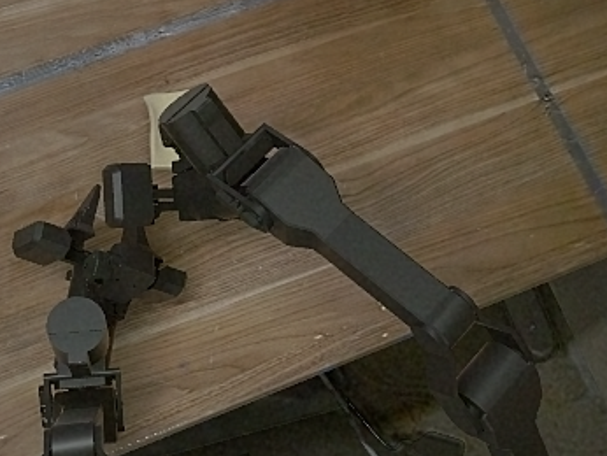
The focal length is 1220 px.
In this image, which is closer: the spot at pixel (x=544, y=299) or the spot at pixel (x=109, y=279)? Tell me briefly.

The spot at pixel (x=109, y=279) sits closer.

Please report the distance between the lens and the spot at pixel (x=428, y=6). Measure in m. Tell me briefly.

Its depth is about 1.58 m.

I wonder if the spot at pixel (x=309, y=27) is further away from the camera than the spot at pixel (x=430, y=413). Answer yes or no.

no

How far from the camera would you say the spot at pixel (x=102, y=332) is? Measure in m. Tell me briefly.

The depth is 1.19 m.

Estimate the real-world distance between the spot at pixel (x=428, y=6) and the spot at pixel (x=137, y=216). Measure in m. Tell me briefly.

roughly 0.60 m

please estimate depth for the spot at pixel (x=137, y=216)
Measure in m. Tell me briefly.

That's 1.17 m.

